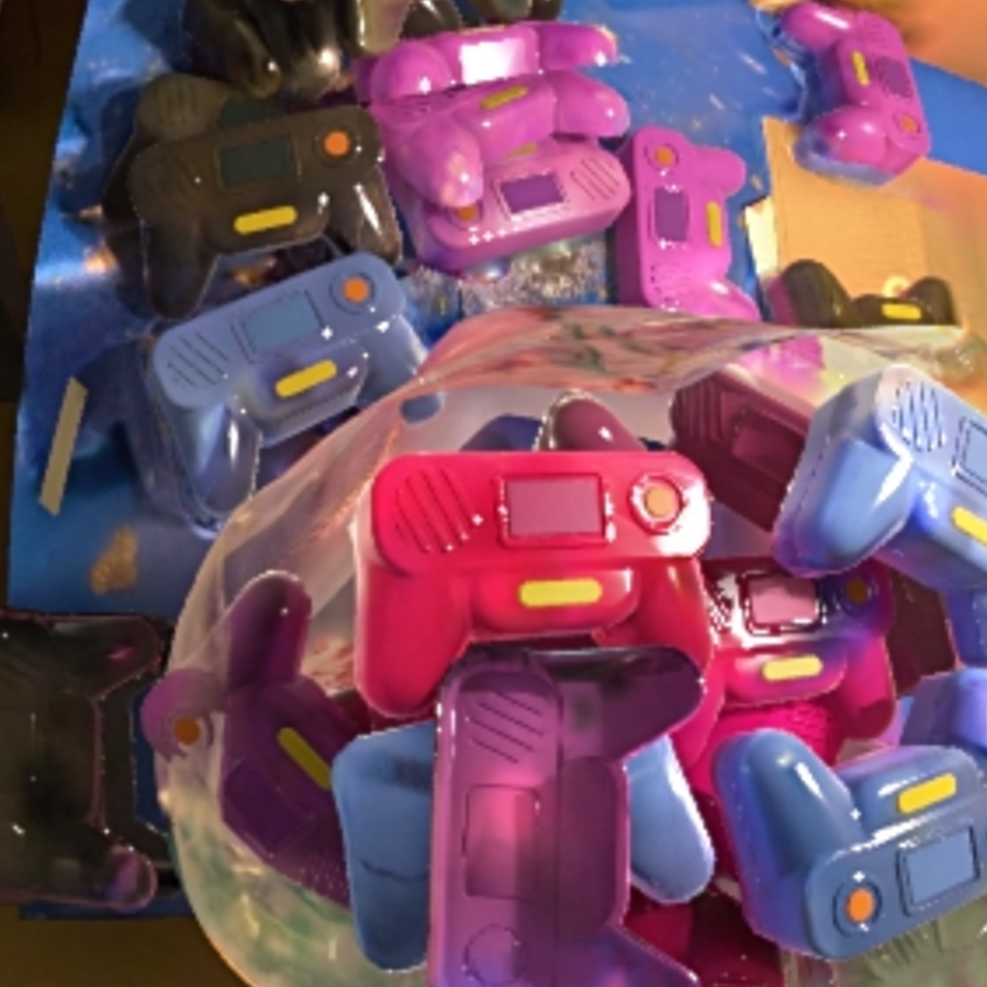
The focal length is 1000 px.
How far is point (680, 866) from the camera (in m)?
0.299
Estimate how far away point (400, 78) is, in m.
0.379
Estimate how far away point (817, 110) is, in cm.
53.5
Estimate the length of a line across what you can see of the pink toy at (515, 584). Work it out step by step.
True size ≈ 10.8 cm
Opposite edges: (357, 584), (703, 584)
Size in the image = 703 - 357 = 346 px
